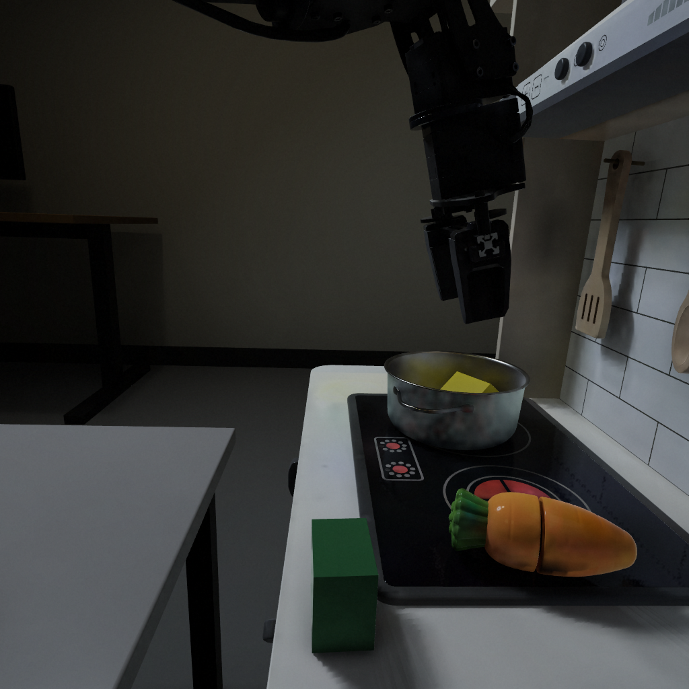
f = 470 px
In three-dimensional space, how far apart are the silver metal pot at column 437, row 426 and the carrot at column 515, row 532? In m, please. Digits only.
0.135
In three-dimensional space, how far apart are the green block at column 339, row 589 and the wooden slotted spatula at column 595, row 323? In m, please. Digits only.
0.325
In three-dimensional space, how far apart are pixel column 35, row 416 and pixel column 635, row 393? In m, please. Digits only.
1.946
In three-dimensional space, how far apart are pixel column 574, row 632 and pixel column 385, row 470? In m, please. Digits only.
0.150
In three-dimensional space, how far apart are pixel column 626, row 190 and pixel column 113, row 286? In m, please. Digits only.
1.905
